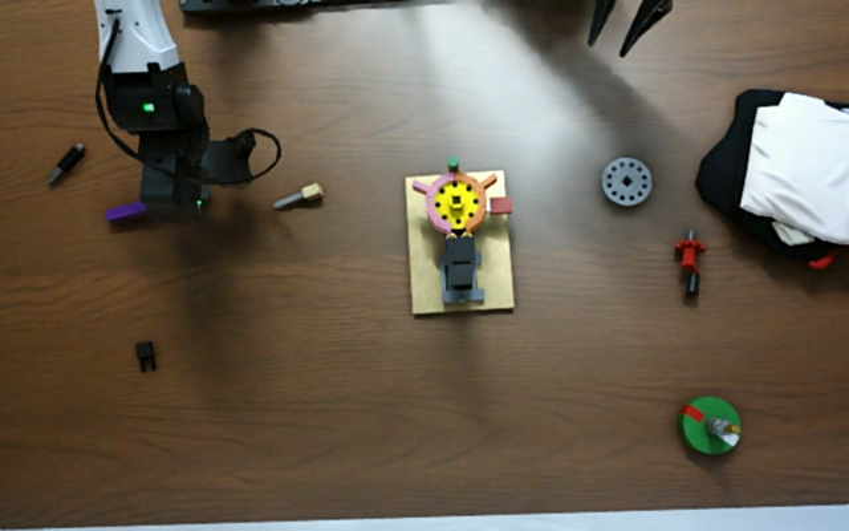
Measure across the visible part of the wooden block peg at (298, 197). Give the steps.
Actual size ≈ 7.5 cm
Edge pixels: (274, 207), (321, 188)
Size in the image = √((321 - 274)² + (207 - 188)²) = 51 px
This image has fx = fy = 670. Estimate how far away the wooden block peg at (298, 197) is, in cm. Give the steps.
Distance from the camera = focal length · actual size / size in the image = 670 · 7.5 / 51 = 98.5 cm
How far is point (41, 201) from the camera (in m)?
1.000
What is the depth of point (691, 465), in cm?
88.8
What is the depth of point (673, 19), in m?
0.994
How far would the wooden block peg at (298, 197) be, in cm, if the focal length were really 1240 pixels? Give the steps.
Distance from the camera = focal length · actual size / size in the image = 1240 · 7.5 / 51 = 182.4 cm
